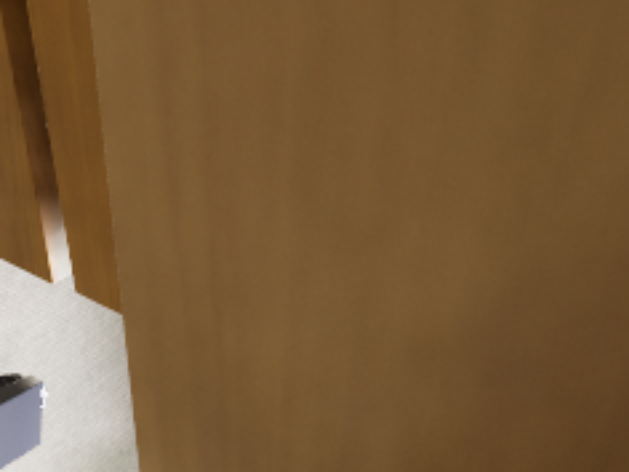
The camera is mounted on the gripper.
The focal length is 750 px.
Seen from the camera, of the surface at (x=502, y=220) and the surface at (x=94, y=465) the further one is the surface at (x=94, y=465).
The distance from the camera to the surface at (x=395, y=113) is 6.7 centimeters.
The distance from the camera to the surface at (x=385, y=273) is 7.4 centimeters.
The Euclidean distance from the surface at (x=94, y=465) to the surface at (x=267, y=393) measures 92.4 centimeters.
